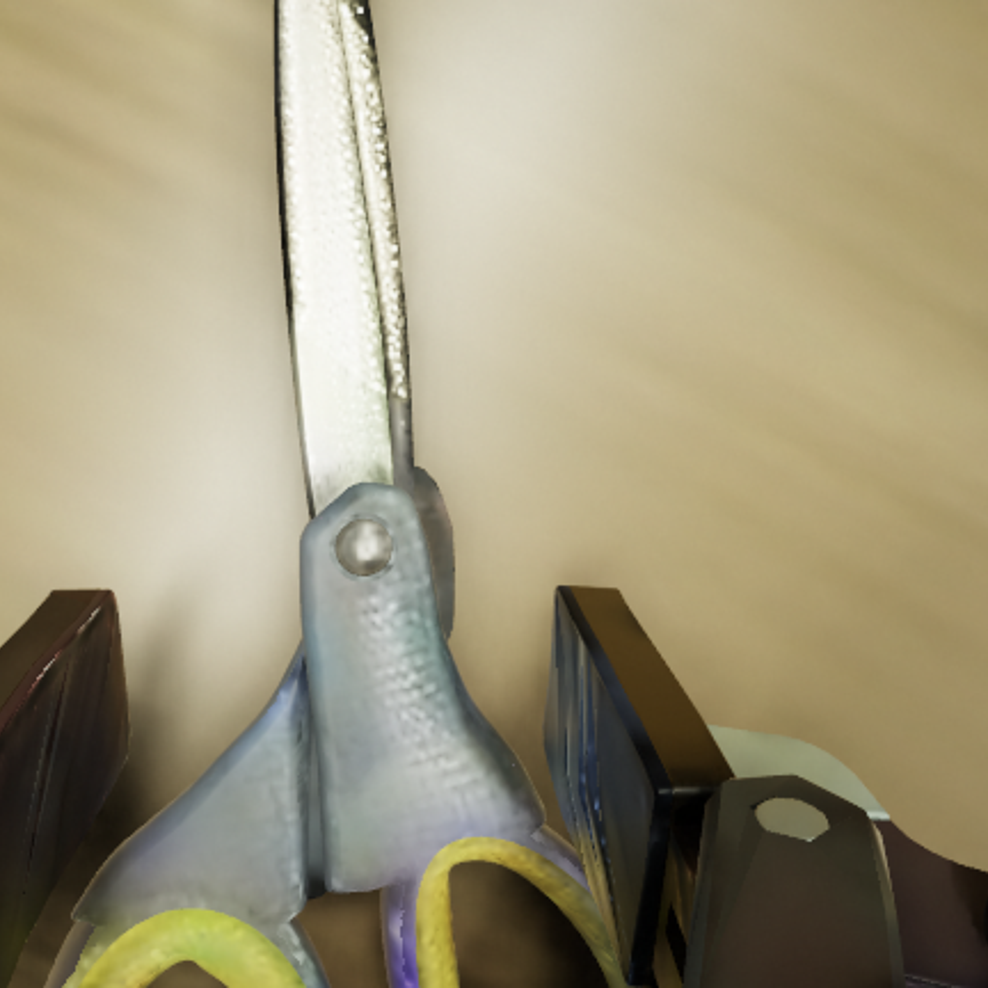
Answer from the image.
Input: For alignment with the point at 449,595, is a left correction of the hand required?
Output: no
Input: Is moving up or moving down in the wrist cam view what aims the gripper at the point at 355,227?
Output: Needs to go up.
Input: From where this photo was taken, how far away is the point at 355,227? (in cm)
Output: About 13 centimetres.
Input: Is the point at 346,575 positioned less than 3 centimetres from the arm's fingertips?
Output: yes
